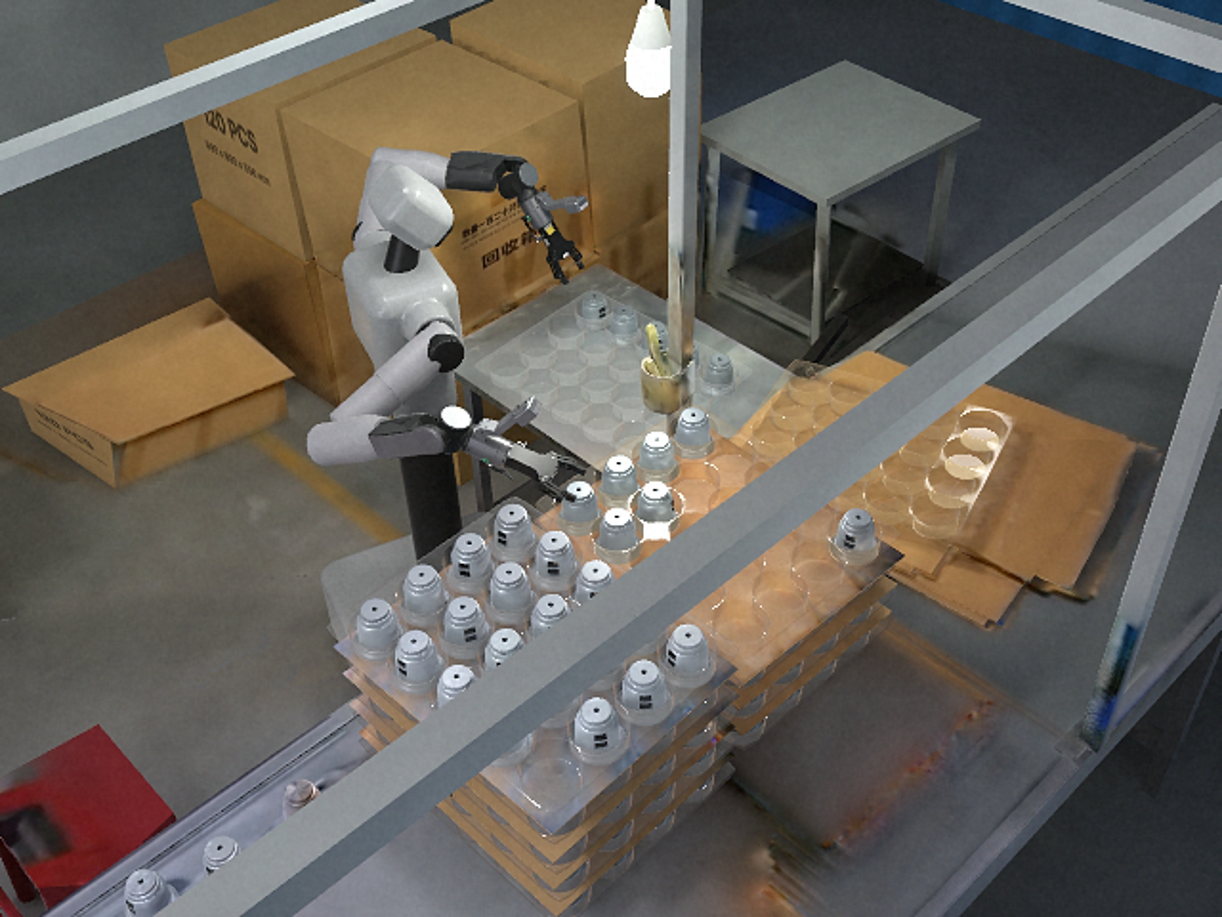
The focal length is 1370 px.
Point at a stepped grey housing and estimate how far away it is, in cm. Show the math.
Pixel: (478, 627)
Edges: (451, 602), (471, 643)
Span in pixels = sqrt((471 - 451)**2 + (643 - 602)**2) = 46 px
Real span ~ 7.9 cm
Distance from the camera = focal length * real span / span in pixels = 1370 * 7.9 / 46 = 235.3 cm
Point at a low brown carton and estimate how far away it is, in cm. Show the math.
Pixel: (209, 404)
Edges: (51, 445), (267, 349)
Span in pixels = sqrt((267 - 51)**2 + (445 - 349)**2) = 236 px
Real span ~ 77.2 cm
Distance from the camera = focal length * real span / span in pixels = 1370 * 77.2 / 236 = 448.2 cm
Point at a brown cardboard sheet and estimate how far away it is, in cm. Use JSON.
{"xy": [969, 577], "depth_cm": 288.3}
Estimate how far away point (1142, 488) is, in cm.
308.9
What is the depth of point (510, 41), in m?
4.094
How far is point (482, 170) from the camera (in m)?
3.311
